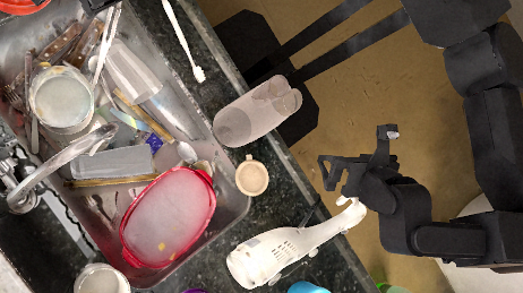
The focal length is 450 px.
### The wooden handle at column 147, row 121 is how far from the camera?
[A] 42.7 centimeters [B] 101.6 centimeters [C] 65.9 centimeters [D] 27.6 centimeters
[B]

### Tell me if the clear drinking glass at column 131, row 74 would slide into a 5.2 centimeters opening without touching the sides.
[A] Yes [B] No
[B]

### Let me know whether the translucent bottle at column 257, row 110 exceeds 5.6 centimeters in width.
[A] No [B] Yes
[B]

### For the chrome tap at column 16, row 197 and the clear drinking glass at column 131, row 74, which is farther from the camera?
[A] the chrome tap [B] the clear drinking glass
[B]

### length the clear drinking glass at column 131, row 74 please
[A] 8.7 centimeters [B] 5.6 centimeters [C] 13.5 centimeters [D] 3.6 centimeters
[C]

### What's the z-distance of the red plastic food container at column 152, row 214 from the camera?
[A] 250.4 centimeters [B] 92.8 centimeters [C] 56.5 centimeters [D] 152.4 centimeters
[B]

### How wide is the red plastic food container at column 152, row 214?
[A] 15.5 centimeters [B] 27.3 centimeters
[A]

